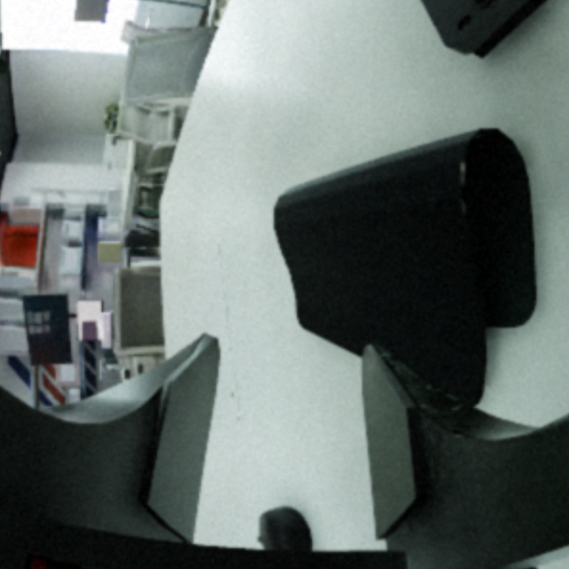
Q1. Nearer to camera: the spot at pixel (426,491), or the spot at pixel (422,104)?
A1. The spot at pixel (426,491)

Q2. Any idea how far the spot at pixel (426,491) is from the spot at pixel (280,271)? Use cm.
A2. 37.6 cm

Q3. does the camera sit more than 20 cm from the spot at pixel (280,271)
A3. Yes

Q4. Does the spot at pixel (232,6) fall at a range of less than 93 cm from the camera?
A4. Yes

